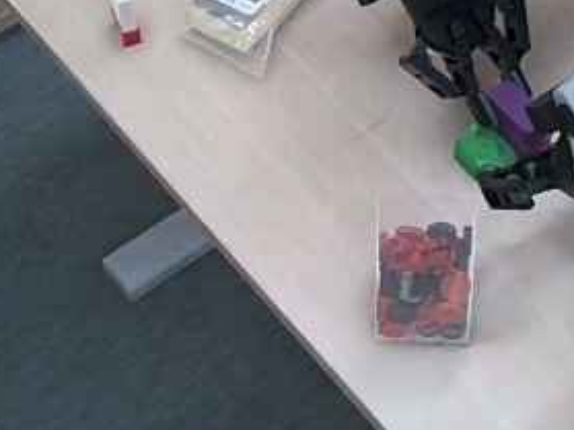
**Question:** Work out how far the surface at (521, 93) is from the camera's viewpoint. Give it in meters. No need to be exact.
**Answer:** 1.5 metres

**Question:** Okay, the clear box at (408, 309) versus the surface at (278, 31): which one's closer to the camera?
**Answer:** the clear box at (408, 309)

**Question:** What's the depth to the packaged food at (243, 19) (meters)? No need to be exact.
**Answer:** 1.6 metres

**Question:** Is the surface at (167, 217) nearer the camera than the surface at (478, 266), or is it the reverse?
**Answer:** the surface at (478, 266)

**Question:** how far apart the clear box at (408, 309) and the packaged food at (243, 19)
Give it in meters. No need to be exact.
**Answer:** 0.4 metres

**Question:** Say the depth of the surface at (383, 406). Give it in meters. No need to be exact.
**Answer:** 1.4 metres

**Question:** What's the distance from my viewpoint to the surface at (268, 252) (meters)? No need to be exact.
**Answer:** 1.5 metres

